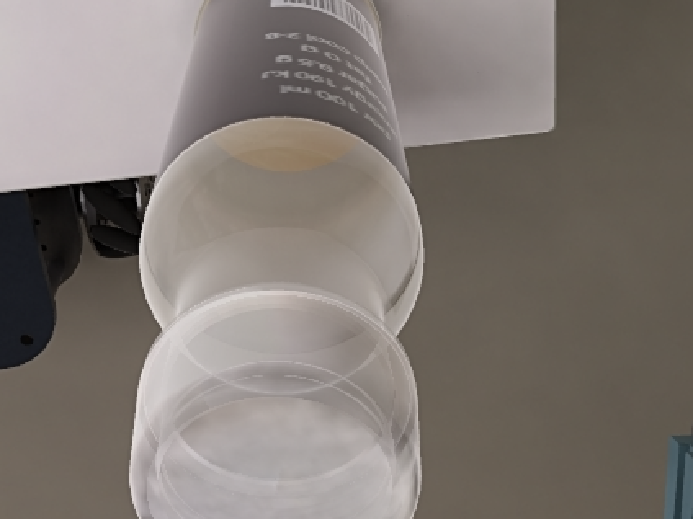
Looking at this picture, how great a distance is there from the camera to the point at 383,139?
0.621 feet

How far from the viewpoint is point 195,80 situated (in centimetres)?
21.4

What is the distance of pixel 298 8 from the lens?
232 mm

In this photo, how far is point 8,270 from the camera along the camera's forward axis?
89.1 cm

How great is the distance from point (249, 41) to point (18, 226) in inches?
27.84

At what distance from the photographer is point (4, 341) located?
3.060ft

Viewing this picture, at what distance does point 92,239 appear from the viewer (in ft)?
3.336

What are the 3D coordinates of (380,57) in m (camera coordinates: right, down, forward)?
(0.008, -0.050, 0.243)

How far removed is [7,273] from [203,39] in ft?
2.339

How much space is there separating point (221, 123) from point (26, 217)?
0.732m

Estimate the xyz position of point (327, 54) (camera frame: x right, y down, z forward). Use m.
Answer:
(-0.004, -0.044, 0.210)

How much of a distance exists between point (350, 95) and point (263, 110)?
2.3cm

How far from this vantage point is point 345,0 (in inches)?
10.00

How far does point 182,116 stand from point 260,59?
0.067 ft

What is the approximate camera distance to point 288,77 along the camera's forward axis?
19.3cm

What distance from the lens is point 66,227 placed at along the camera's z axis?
1022mm

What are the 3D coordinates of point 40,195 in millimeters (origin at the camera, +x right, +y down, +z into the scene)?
(-317, -67, 1001)

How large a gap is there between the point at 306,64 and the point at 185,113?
2.7cm
